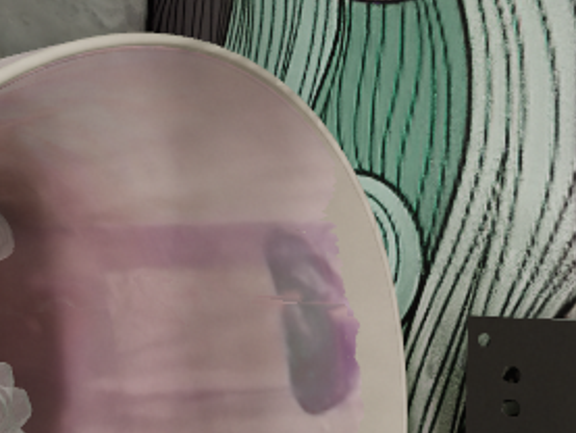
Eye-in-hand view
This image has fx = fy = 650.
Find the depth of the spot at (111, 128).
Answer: about 24.7 cm
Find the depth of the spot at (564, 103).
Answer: about 42.0 cm
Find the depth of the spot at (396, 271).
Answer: about 46.8 cm
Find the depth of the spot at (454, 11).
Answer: about 46.7 cm
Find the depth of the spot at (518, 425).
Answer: about 26.4 cm
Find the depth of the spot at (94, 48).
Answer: about 14.8 cm
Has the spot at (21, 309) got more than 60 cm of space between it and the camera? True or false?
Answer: false
